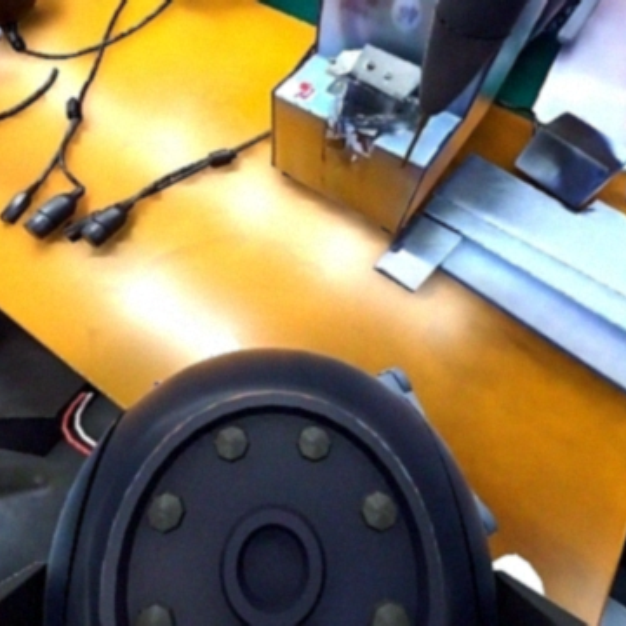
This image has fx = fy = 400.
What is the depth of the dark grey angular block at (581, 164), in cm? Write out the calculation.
Actual size ≈ 6.6 cm
Edges: (536, 132), (607, 182)
Size in pixels = √((607 − 536)² + (182 − 132)²) = 87 px
Distance = focal length × actual size / size in pixels = 400 × 6.6 / 87 = 30.3 cm
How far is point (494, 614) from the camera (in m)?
0.078
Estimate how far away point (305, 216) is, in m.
0.339
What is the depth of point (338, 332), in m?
0.295
